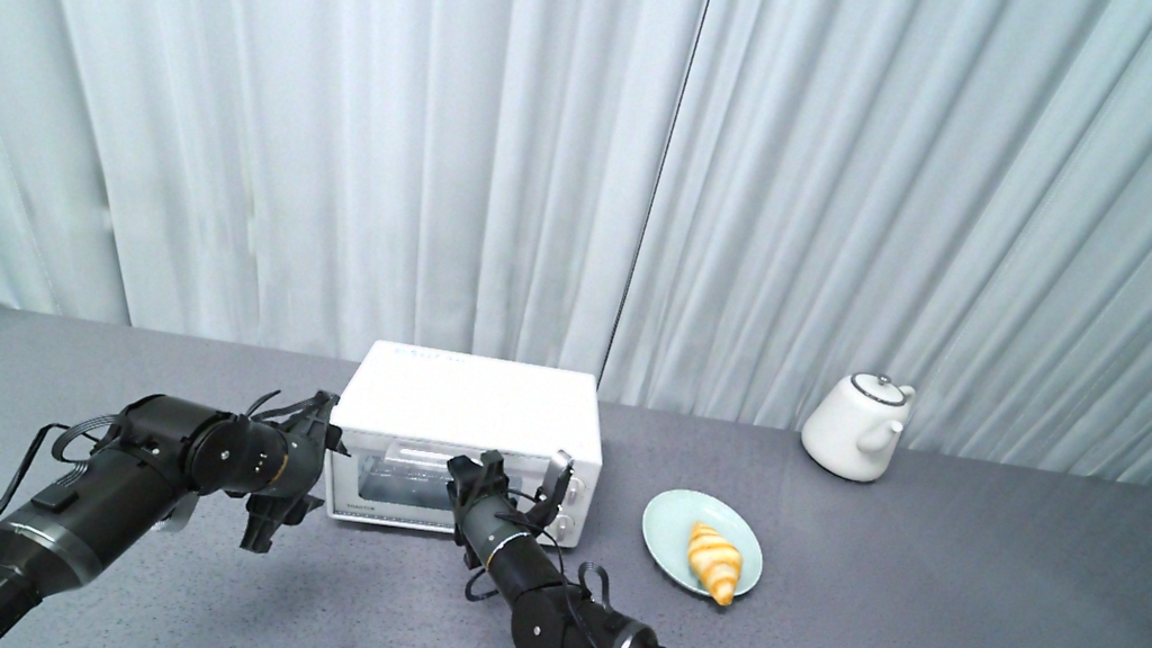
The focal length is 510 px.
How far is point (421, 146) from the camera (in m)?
0.864
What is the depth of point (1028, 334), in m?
1.113
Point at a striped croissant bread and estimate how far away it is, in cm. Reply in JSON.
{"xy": [726, 572], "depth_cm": 73.2}
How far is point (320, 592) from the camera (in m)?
0.652
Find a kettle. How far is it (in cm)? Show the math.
Pixel: (844, 444)
Edge pixels: (832, 473), (881, 373)
Apparent size = sqrt((881 - 832)**2 + (473 - 373)**2) = 111 px
Real size ~ 22.7 cm
Depth = focal length * real size / apparent size = 510 * 22.7 / 111 = 104.3 cm
